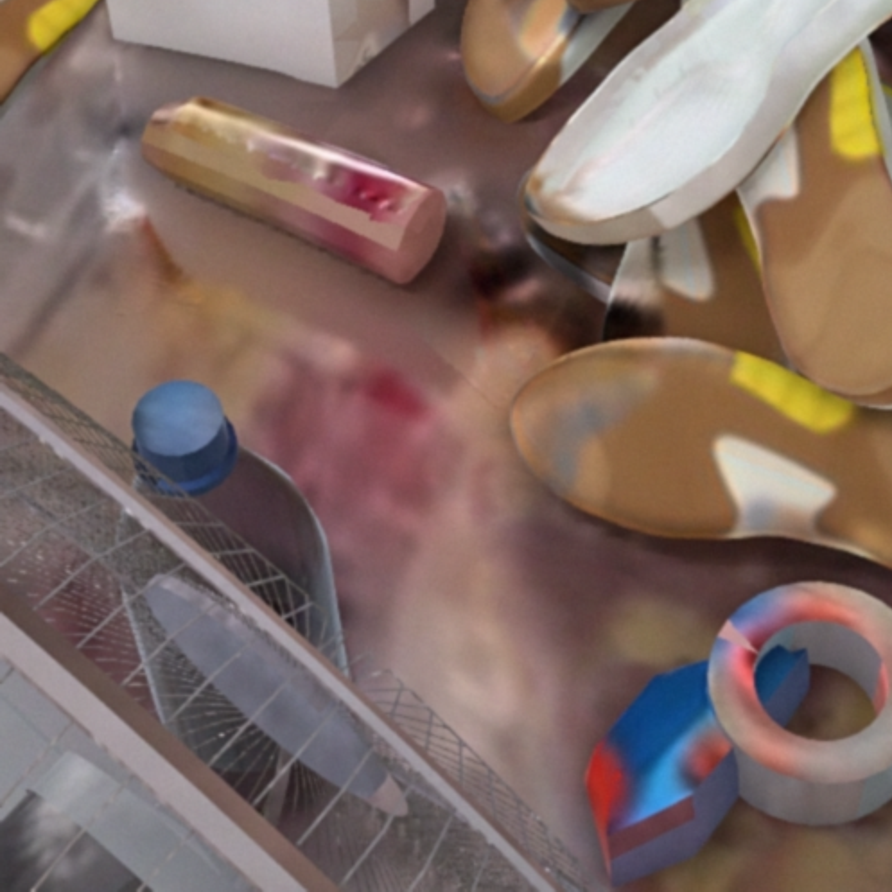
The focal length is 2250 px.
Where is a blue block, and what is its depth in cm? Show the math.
Position in the image: (704, 760)
Edge pixels: (726, 620), (783, 819)
Size in pixels = sqrt((783 - 726)^2 + (819 - 620)^2) = 207 px
Real size: about 9.1 cm
Depth = focal length * real size / size in pixels = 2250 * 9.1 / 207 = 98.9 cm
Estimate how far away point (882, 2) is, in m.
1.06
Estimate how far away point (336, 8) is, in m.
1.22
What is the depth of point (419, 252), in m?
1.16
